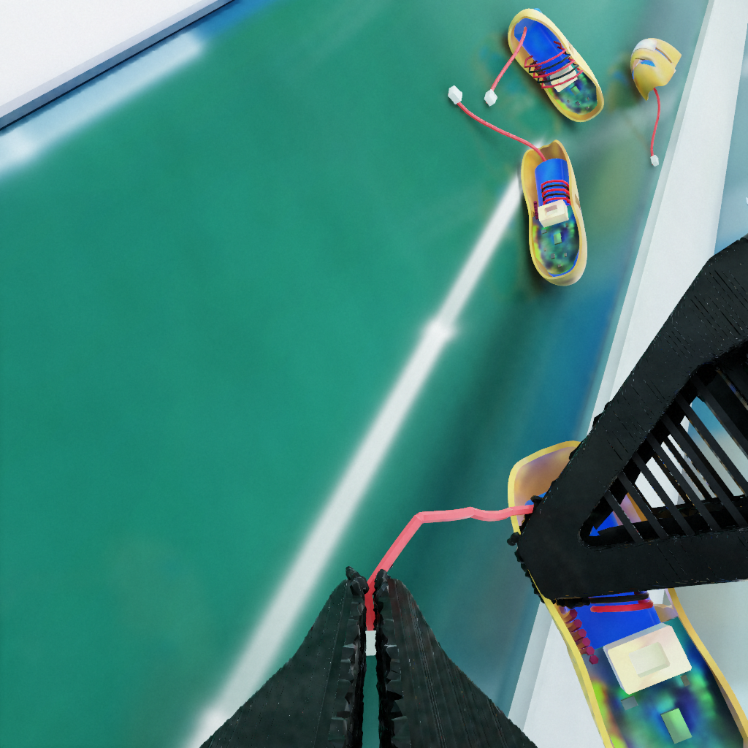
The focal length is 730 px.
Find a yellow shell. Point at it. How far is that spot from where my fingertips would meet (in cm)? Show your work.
Where the fingertips would meet: pixel (371, 599), depth ≈ 14.1 cm
Yellow shell: pixel (560, 196), depth ≈ 41.9 cm
Forward = object depth - fingertip depth = 41.9 - 14.1 = 27.8 cm
Right of the fingertips ≈ 10.8 cm
Down from the fingertips ≈ -14.6 cm
Straight-line distance = √(forward² + right² + down²) = √(27.8² + 10.8² + (-14.6)²) = 33.2 cm
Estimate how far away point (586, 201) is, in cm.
50.0
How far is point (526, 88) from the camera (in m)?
0.476
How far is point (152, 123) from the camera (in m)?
0.245
